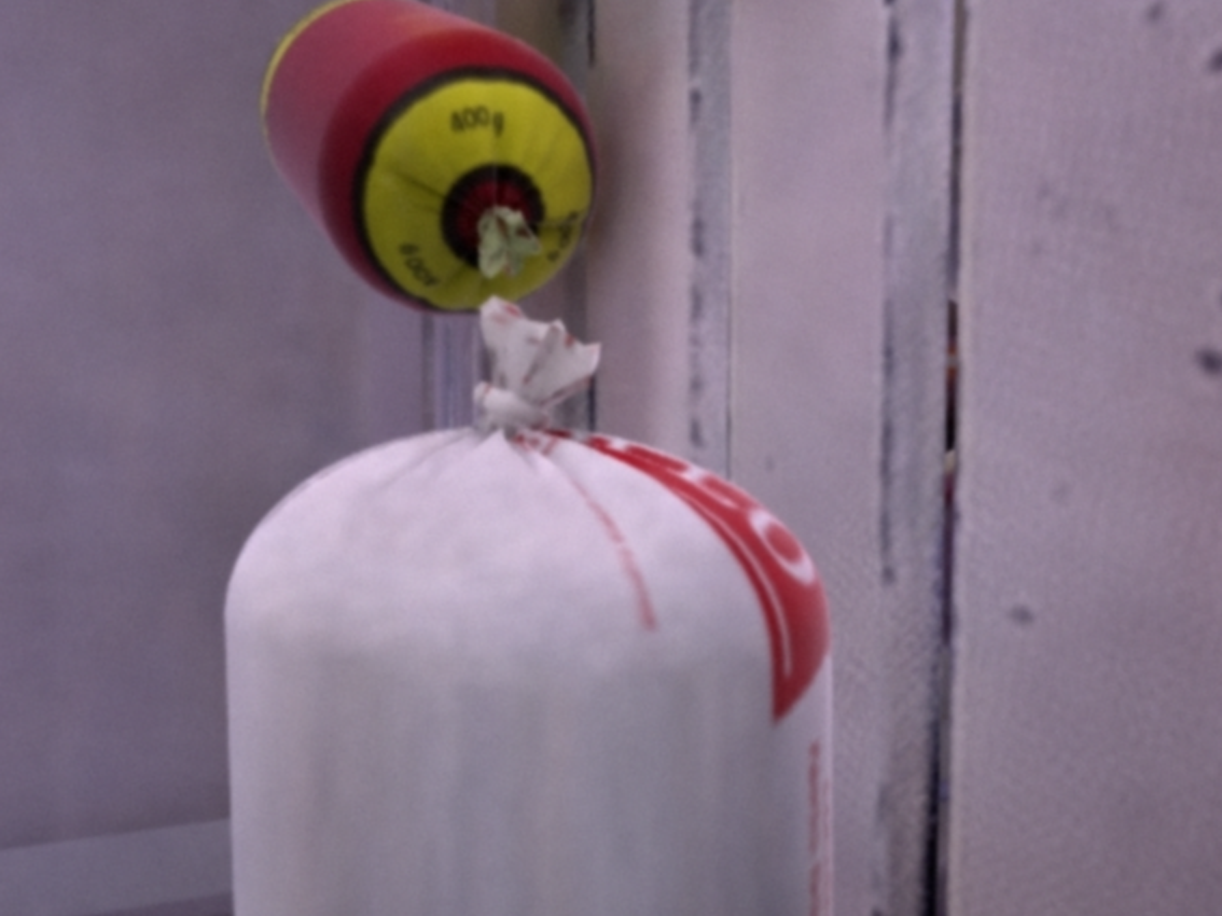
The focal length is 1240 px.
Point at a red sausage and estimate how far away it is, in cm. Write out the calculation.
Pixel: (477, 197)
Edges: (321, 228), (548, 58)
Span in pixels = √((548 − 321)² + (228 − 58)²) = 284 px
Physical span ≈ 6.0 cm
Distance from the camera = focal length × physical span ÷ span in pixels = 1240 × 6.0 ÷ 284 = 26.2 cm
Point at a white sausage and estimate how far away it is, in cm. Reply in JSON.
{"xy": [649, 815], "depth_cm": 10.2}
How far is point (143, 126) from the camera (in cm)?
49.1
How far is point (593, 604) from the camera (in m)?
0.102
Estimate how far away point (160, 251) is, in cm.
49.7
